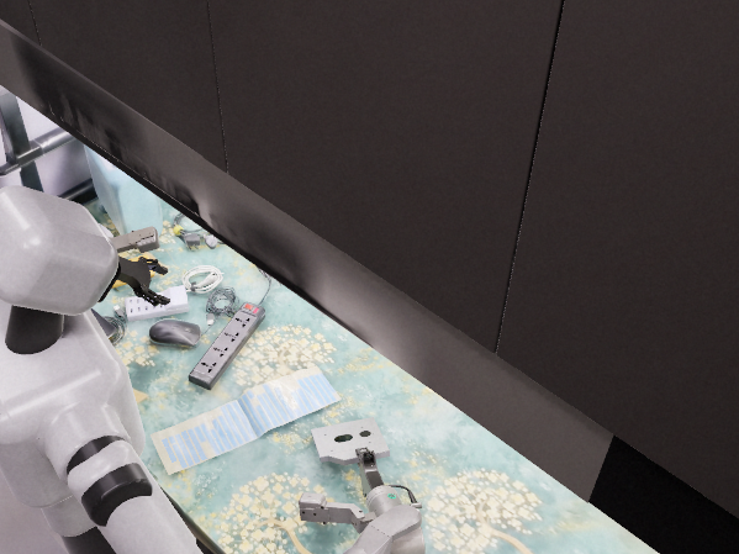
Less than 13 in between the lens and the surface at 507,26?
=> Nope.
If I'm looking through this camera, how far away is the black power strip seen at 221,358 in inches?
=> 72.2
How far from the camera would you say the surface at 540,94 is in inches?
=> 29.4
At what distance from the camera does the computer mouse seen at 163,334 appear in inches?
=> 73.8
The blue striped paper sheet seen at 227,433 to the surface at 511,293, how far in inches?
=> 38.2
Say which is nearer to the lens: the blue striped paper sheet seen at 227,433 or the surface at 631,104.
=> surface at 631,104
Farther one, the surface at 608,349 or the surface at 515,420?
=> surface at 515,420
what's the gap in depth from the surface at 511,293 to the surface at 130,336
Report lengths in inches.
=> 39.2
